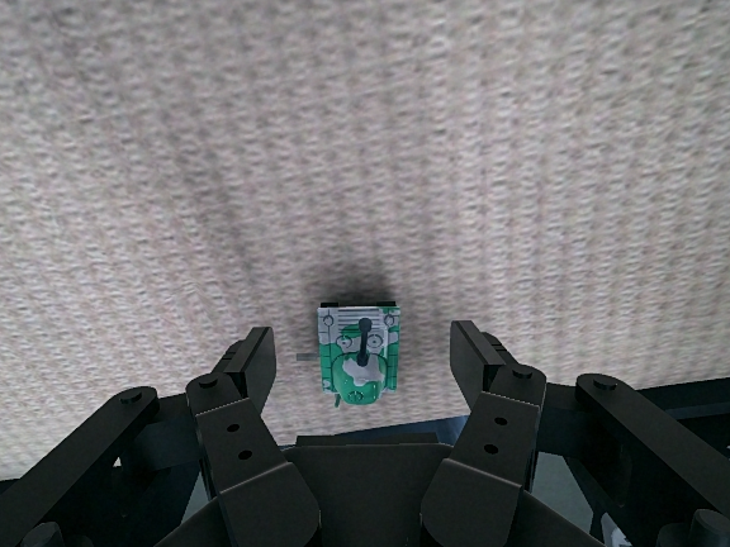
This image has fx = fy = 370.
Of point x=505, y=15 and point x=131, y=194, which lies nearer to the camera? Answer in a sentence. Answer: Point x=505, y=15 is closer.
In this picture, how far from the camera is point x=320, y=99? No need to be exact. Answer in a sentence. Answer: Point x=320, y=99 sits about 0.13 m away.
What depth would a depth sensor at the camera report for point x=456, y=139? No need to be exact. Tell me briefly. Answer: Around 0.14 m.
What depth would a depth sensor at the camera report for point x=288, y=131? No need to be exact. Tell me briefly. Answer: Close to 0.13 m.
